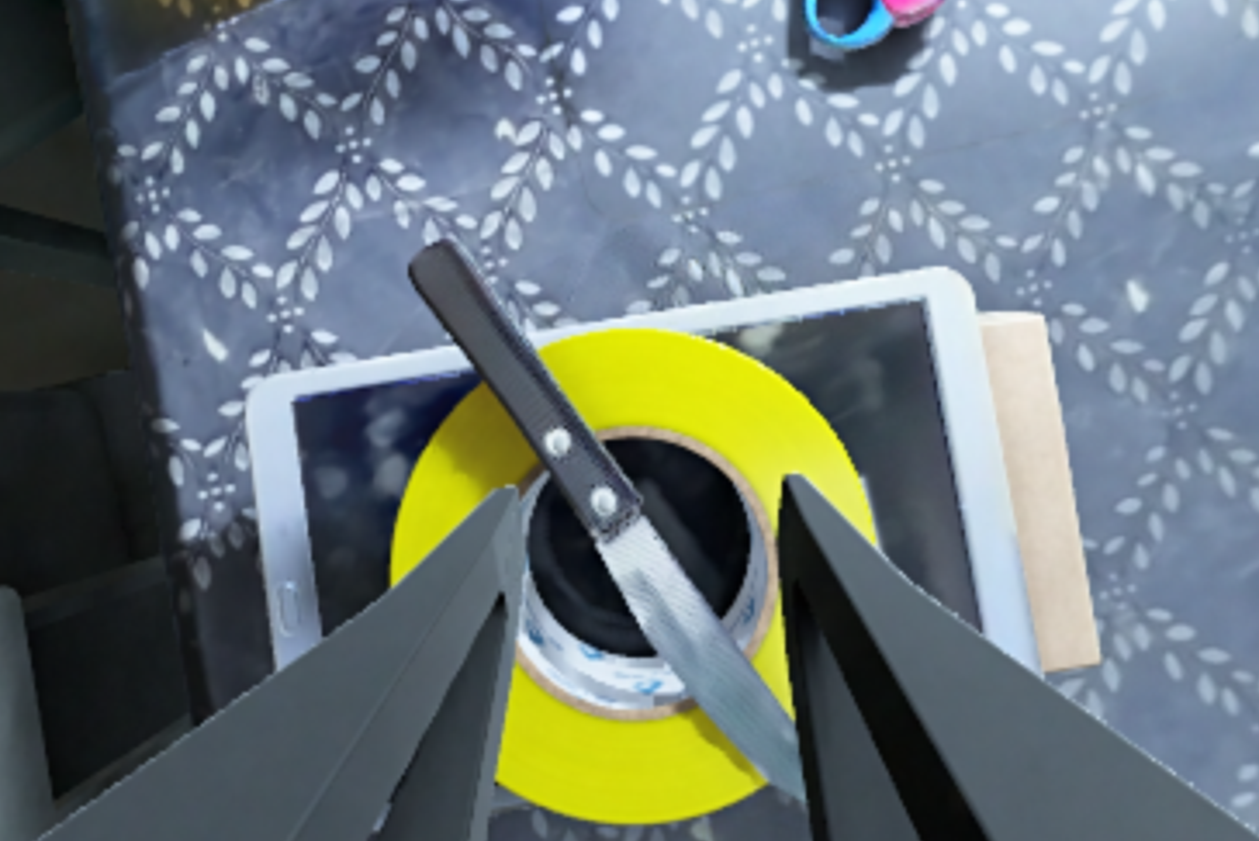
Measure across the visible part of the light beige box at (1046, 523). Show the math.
Actual size ≈ 12.4 cm
Edges: (1010, 311), (1072, 669)
Apparent size = sqrt((1072 - 1010)^2 + (669 - 311)^2) = 363 px
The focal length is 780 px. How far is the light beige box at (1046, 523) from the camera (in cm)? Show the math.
Distance from the camera = focal length * actual size / apparent size = 780 * 12.4 / 363 = 26.6 cm
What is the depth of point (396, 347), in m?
0.314
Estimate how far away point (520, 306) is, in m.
0.316
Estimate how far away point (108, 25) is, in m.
0.321
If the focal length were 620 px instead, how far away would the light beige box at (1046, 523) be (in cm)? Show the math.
Distance from the camera = focal length * actual size / apparent size = 620 * 12.4 / 363 = 21.2 cm
